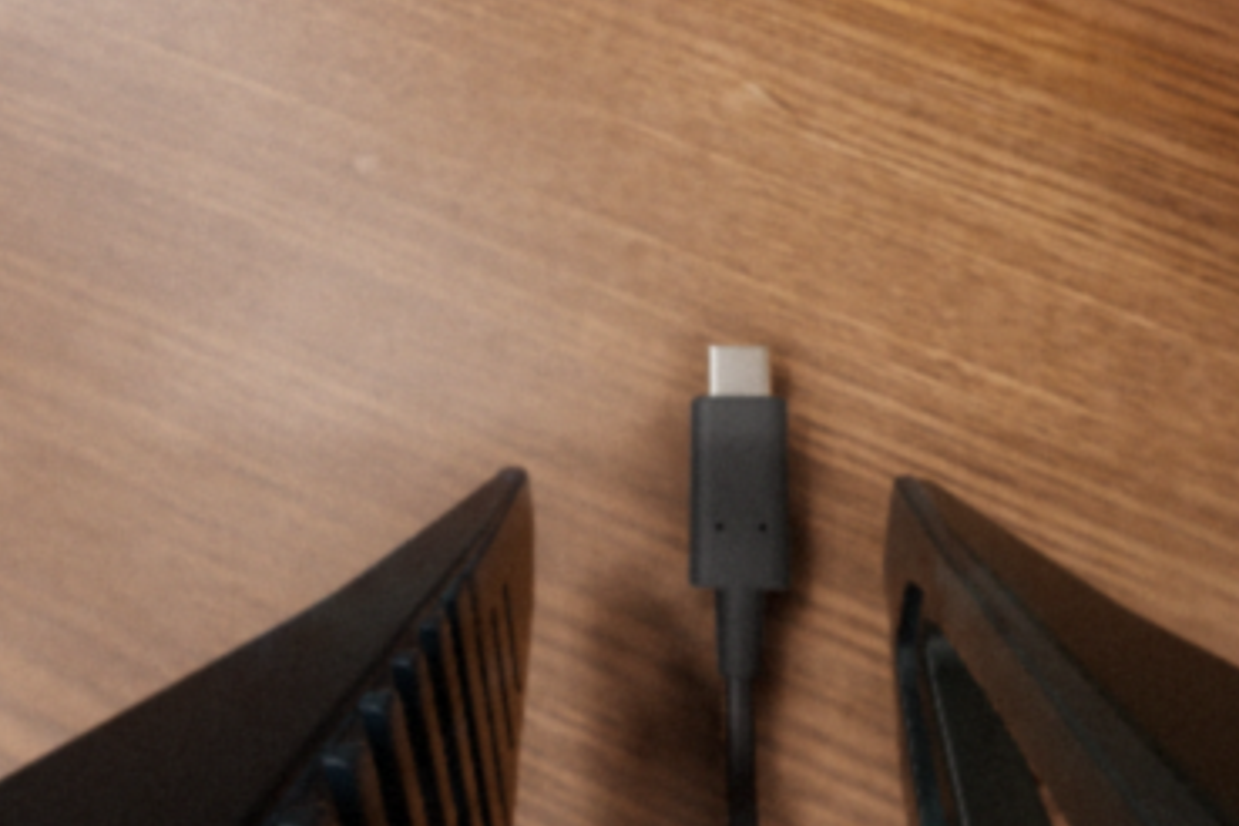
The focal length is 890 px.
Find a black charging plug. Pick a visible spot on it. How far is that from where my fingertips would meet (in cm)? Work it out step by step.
Where the fingertips would meet: pixel (707, 526), depth ≈ 9.5 cm
Black charging plug: pixel (726, 495), depth ≈ 10.4 cm
Forward = object depth − fingertip depth = 10.4 − 9.5 = 0.9 cm
Right of the fingertips ≈ 0.2 cm
Down from the fingertips ≈ -0.1 cm
Total distance = √(forward² + right² + down²) = √(0.9² + 0.2² + (-0.1)²) = 0.9 cm
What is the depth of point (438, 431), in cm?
11.3
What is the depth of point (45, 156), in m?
0.123
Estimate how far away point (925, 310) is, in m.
0.118
